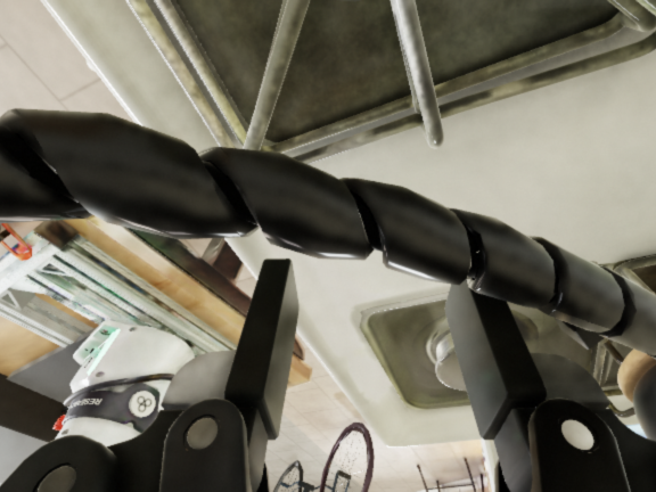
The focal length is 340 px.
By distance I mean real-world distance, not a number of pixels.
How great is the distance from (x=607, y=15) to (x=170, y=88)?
23.1 cm

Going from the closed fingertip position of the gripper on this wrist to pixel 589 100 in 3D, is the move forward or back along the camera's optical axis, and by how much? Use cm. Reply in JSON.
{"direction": "forward", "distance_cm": 8.8}

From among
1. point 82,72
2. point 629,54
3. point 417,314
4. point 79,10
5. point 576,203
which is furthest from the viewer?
point 82,72

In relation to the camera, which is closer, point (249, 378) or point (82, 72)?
point (249, 378)

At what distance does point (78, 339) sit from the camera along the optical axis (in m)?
0.641

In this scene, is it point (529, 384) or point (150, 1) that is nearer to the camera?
point (529, 384)

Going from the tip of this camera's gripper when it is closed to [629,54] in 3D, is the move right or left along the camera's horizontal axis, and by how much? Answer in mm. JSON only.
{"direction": "right", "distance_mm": 120}

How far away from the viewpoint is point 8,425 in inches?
31.43

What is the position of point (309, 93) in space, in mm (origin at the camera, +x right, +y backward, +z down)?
(-10, -207, -92)

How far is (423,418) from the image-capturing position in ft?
1.488

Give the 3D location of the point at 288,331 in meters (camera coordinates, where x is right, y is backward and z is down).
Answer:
(-0.009, -0.085, 0.021)

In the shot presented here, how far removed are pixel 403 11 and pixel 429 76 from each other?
0.075 feet

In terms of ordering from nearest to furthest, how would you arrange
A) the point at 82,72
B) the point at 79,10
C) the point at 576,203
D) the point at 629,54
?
the point at 629,54 < the point at 79,10 < the point at 576,203 < the point at 82,72

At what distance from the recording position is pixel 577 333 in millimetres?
71

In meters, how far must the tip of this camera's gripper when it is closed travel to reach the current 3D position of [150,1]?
0.186

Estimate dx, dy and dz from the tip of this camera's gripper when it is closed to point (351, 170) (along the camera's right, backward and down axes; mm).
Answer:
(4, -131, -60)

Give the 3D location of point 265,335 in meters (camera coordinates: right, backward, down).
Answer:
(-0.012, -0.070, 0.018)

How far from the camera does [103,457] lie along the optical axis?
53 mm

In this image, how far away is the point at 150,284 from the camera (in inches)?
22.99

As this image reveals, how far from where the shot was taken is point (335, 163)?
0.738 ft

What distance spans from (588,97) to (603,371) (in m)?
0.317

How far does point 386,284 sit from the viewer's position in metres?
0.293

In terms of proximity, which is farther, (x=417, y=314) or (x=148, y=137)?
(x=417, y=314)

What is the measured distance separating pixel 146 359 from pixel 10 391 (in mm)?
530

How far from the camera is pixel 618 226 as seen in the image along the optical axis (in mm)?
233

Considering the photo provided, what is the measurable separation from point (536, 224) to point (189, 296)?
0.538 m

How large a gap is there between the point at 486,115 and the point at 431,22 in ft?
0.197
